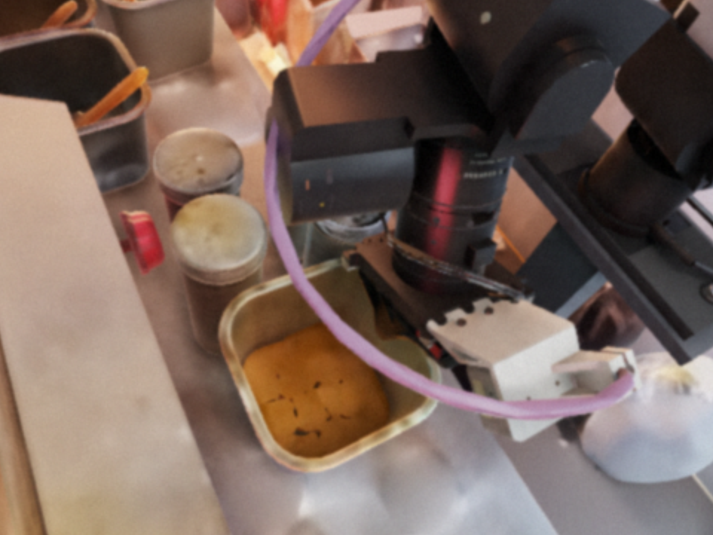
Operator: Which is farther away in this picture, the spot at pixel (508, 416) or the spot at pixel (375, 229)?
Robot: The spot at pixel (375, 229)
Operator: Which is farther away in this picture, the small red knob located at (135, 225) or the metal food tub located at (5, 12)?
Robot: The metal food tub
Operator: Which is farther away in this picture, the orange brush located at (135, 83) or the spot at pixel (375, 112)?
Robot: The orange brush located at (135, 83)
